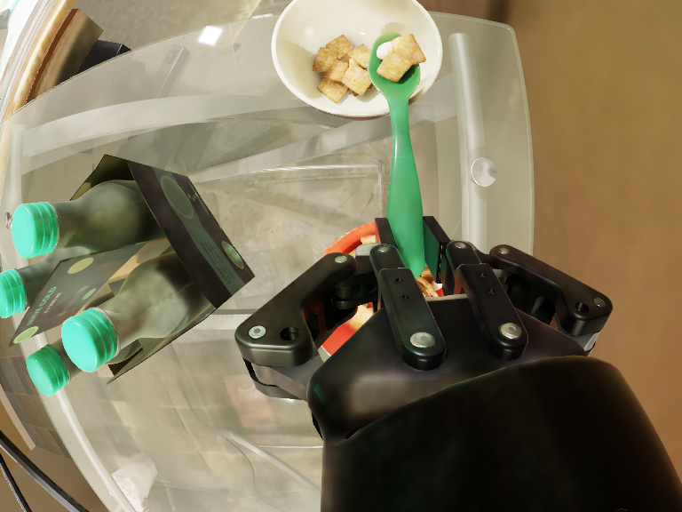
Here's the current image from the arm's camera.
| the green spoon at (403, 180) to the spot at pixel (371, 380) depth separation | 8.8 cm |
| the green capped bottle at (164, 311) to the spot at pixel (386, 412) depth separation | 8.0 cm |
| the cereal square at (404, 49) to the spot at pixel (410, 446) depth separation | 11.9 cm |
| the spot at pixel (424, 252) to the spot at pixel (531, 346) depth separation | 8.8 cm |
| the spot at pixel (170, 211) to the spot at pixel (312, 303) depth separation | 7.4 cm |
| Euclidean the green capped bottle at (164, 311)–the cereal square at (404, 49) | 20.6 cm |
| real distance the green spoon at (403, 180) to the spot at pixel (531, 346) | 11.0 cm |
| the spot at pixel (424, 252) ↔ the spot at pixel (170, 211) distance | 15.9 cm |
